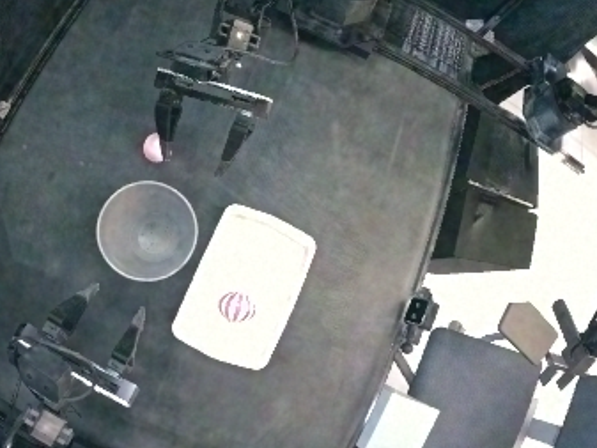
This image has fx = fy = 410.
Determine the distance from the grey rounded container at [165, 255] to the surface at [457, 186]. In centimeters, please.
Answer:
Approx. 85.3 cm
Can you tell how far the pale pink tray at [259, 257] is from the camera? In centimeters, please.
Answer:
Approx. 60.2 cm
Less than 90 cm between the lens and the surface at [227, 96]? Reply YES or NO.
Answer:
YES
Say how far the pale pink tray at [259, 257] is from the chair at [496, 420]. In centimeters, please.
Answer:
Approx. 96.9 cm
How far away does the chair at [496, 420] sit from the point where this was shot? In centimeters, please.
Answer:
Approx. 104.3 cm
What's the distance from my viewpoint to the grey rounded container at [165, 255]? In centimeters, please.
Answer:
Approx. 56.6 cm
What's the z-distance of the surface at [403, 300] from the camera? In centimeters, please.
Answer:
Approx. 65.5 cm
Please compute the straight-line distance between the surface at [527, 144] and the surface at [227, 96]. In centimeters, please.
Answer:
Approx. 94.9 cm
